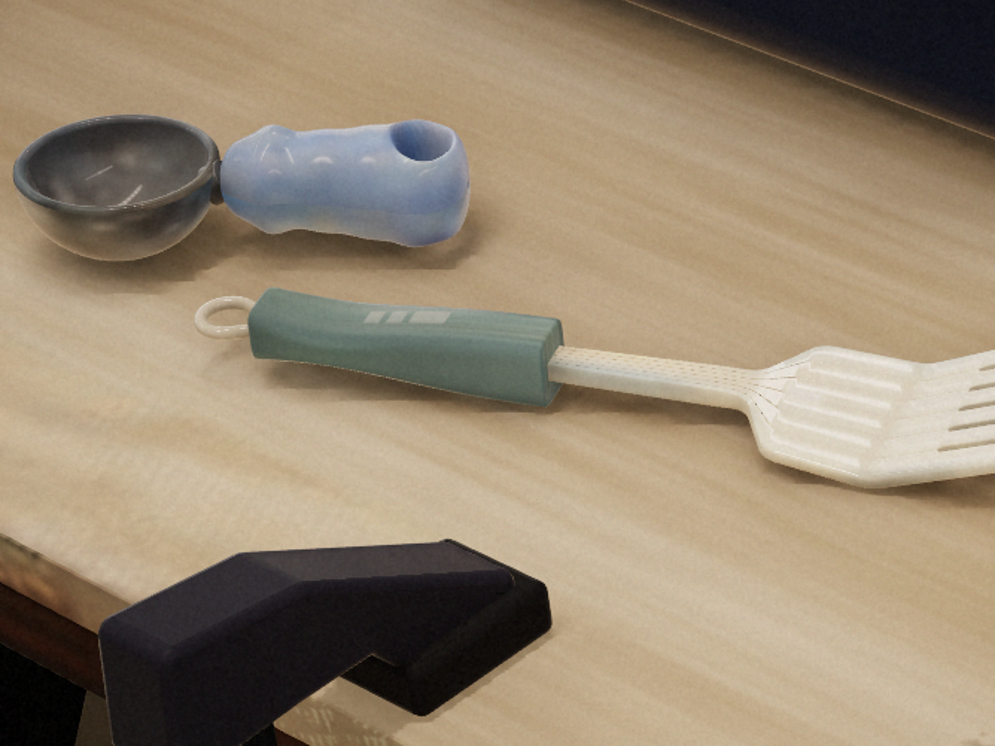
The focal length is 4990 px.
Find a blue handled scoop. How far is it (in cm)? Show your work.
Location: (169, 177)
Edges: (14, 187), (470, 187)
Apparent size = 470 − 14 = 456 px
Real size ≈ 8.7 cm
Depth = focal length × real size / apparent size = 4990 × 8.7 / 456 = 95.2 cm
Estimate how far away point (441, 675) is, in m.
0.827
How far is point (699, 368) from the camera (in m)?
0.896
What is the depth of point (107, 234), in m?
0.946
